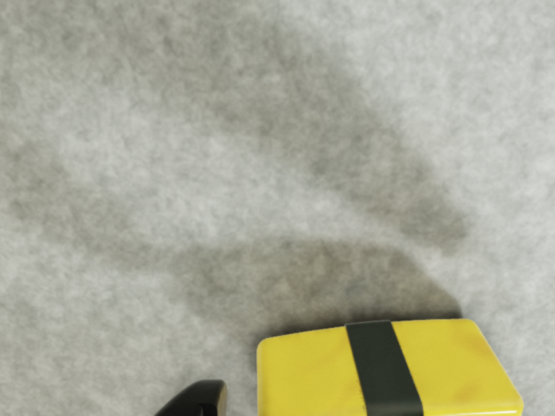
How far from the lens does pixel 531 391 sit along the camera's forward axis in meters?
0.10

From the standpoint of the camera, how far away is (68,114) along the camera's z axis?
79mm

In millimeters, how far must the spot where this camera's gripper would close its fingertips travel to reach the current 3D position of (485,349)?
29

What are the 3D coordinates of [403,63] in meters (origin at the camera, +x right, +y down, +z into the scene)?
(0.021, -0.024, 0.076)

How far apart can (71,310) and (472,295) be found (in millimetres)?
77

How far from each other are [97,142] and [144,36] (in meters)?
0.02

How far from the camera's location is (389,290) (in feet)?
0.29

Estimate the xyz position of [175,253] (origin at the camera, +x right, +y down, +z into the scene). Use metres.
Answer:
(-0.019, 0.008, 0.087)

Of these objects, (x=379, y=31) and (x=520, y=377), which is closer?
(x=379, y=31)

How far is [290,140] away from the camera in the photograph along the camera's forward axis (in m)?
0.08

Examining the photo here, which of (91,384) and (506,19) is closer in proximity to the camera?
(506,19)

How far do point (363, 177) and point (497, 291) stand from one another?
0.04m

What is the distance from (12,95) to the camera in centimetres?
7.8

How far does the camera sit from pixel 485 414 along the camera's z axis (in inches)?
2.78

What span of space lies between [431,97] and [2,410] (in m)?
0.10

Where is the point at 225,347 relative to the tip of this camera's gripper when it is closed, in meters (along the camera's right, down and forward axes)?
(-0.018, -0.002, 0.017)

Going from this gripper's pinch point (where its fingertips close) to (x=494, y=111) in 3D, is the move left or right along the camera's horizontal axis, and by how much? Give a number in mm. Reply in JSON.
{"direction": "right", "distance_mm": 29}

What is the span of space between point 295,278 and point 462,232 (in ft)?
0.10

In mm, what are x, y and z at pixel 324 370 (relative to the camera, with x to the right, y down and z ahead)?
(8, 27, 77)

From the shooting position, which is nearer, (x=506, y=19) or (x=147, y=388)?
(x=506, y=19)

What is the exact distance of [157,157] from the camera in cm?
8.1

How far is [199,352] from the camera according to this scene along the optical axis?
9.4 cm

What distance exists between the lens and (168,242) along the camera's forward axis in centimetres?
8.6

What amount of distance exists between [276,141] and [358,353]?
39mm
